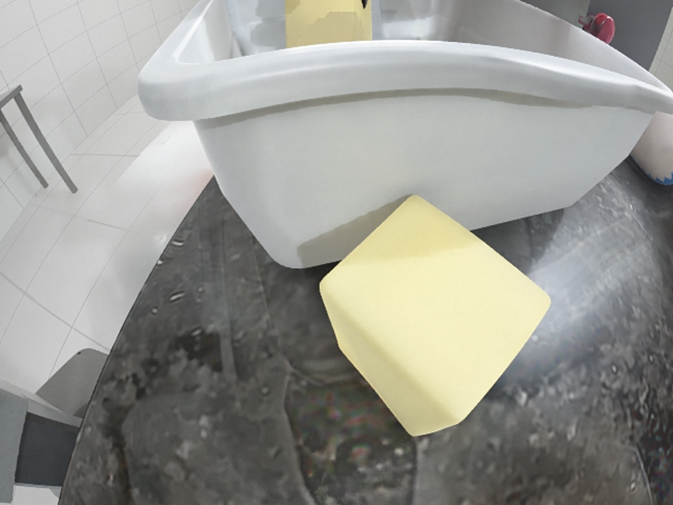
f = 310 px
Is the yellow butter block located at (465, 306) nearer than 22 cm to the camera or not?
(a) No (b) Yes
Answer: (b) Yes
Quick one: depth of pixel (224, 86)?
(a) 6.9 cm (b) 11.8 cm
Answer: (a) 6.9 cm
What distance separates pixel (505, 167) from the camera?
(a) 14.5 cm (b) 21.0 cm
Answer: (a) 14.5 cm
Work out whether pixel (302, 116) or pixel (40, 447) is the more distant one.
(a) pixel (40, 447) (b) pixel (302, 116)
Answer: (a) pixel (40, 447)
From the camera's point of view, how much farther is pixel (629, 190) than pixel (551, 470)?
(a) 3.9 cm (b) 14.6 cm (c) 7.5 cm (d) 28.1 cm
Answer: (b) 14.6 cm
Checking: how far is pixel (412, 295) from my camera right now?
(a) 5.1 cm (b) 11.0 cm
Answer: (b) 11.0 cm
